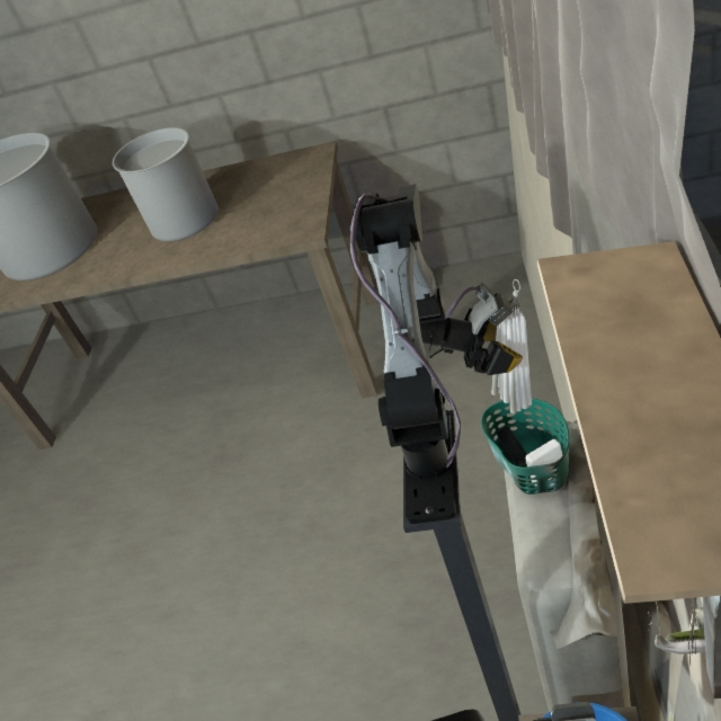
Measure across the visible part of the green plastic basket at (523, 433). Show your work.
Real size ≈ 16.6 cm
Opposite edges: (497, 461), (567, 426)
Size in the image = √((567 - 497)² + (461 - 426)²) = 78 px
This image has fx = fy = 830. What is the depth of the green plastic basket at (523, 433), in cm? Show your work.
Depth = focal length · real size / size in the image = 830 · 16.6 / 78 = 176.6 cm
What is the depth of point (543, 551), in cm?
159.0
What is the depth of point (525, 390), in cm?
155.7
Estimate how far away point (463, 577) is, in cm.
139.0
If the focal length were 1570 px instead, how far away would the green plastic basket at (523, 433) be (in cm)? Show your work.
Depth = focal length · real size / size in the image = 1570 · 16.6 / 78 = 334.1 cm
